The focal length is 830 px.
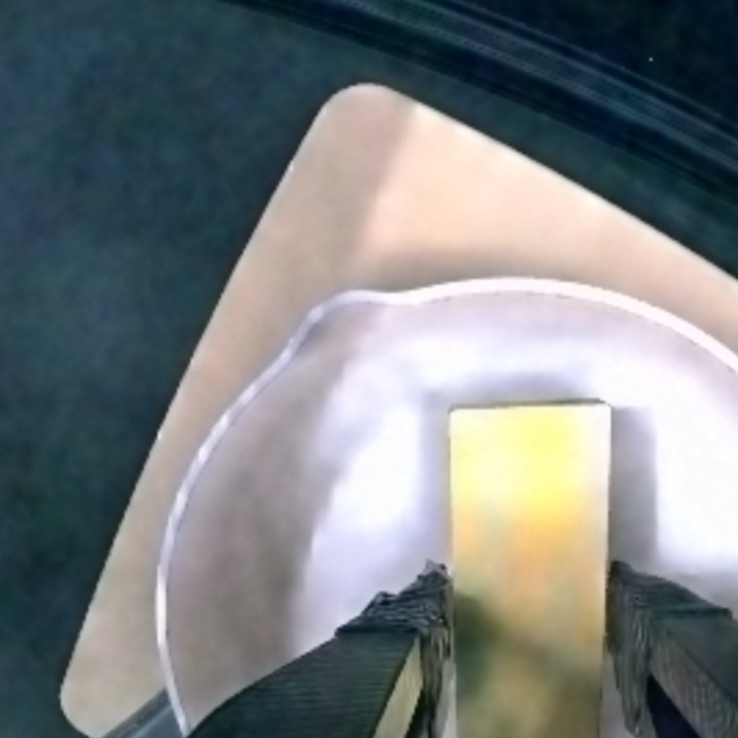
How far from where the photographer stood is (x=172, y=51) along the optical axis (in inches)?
10.58

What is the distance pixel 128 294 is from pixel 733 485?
205 mm

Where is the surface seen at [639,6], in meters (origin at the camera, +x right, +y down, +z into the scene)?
(0.070, -0.102, 0.206)

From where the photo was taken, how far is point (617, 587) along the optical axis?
128 millimetres

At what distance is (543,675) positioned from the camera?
0.128 meters

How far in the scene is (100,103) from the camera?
0.272 m

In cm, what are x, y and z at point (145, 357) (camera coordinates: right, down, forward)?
(-7.5, -0.5, 27.3)

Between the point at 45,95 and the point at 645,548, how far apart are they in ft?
0.819

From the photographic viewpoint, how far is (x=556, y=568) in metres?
0.128

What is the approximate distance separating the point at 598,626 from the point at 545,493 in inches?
0.96

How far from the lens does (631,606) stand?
0.115m

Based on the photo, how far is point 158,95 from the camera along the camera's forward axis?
27.0 centimetres

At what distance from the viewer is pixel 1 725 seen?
28.5cm

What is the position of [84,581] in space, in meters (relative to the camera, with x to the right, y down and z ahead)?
(-0.104, 0.072, 0.278)

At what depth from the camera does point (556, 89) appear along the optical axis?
23.9 cm
